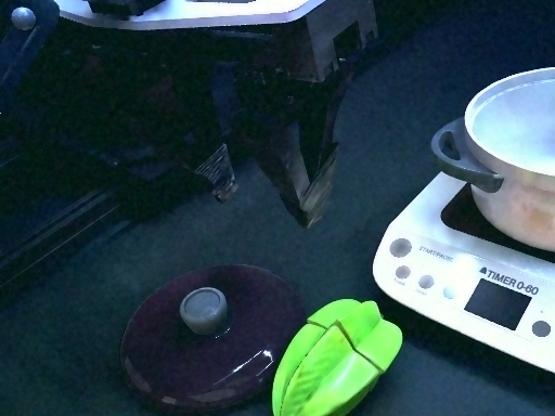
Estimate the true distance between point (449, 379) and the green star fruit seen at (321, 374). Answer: 72 millimetres
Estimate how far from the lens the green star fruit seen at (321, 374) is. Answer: 288 millimetres
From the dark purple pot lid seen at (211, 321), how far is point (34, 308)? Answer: 149 millimetres
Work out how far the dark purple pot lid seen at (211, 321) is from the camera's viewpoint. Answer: 336 millimetres
